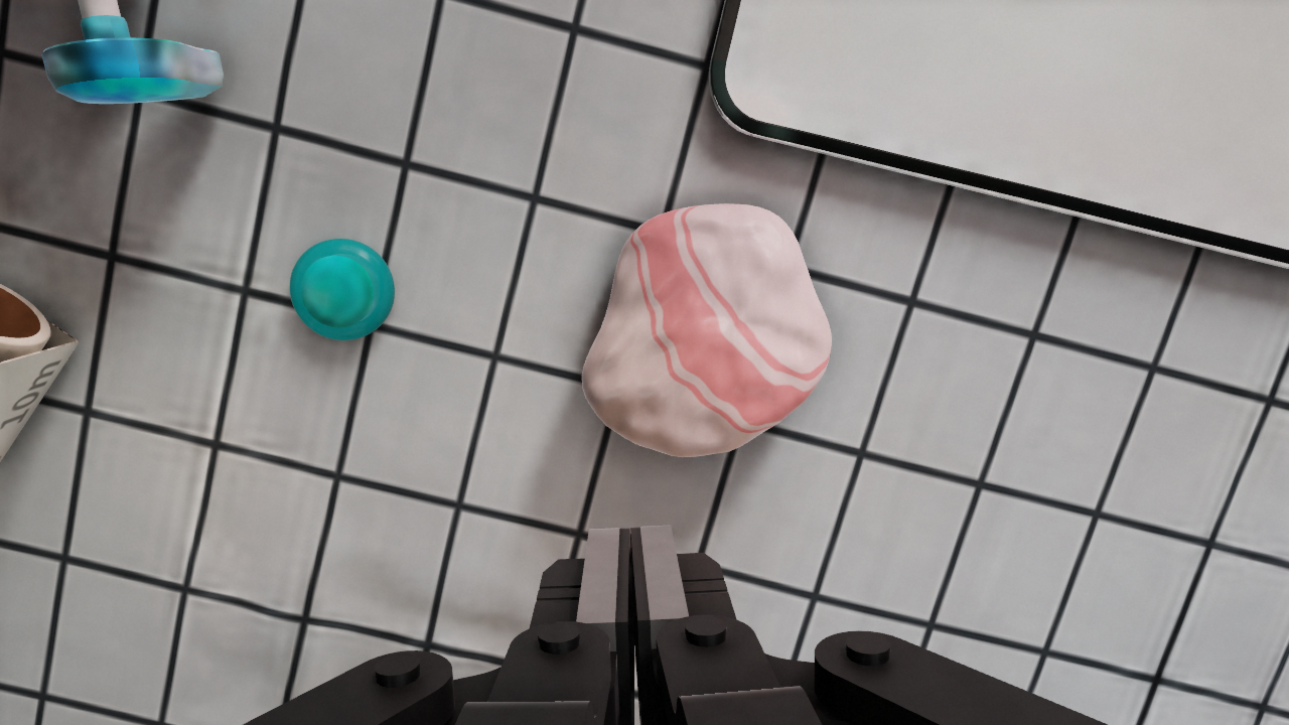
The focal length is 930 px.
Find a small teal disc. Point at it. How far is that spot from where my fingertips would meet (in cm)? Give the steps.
Where the fingertips would meet: at (633, 599), depth ≈ 15.1 cm
Small teal disc: at (325, 290), depth ≈ 26.2 cm
Ahead = object depth - fingertip depth = 26.2 - 15.1 = 11.1 cm
Right of the fingertips ≈ -8.7 cm
Down from the fingertips ≈ -5.8 cm
Straight-line distance = sqrt(ahead^2 + right^2 + down^2) = sqrt(11.1^2 + (-8.7)^2 + (-5.8)^2) = 15.2 cm
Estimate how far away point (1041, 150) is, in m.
0.262
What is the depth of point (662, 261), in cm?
25.5
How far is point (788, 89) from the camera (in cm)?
25.8
